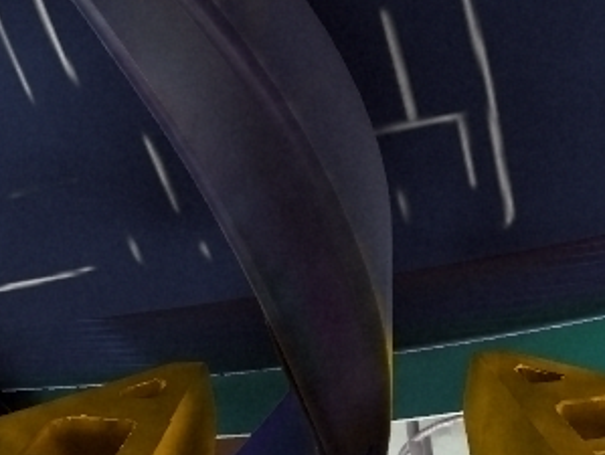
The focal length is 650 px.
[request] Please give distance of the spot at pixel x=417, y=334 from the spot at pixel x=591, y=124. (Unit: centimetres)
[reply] Around 5.3 cm.
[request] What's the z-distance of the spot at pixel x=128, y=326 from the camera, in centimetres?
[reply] The spot at pixel x=128, y=326 sits about 13.5 cm away.
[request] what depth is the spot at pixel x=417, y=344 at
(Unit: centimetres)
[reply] Somewhere near 12.6 cm.
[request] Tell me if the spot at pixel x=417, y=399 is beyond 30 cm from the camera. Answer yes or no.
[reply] No.
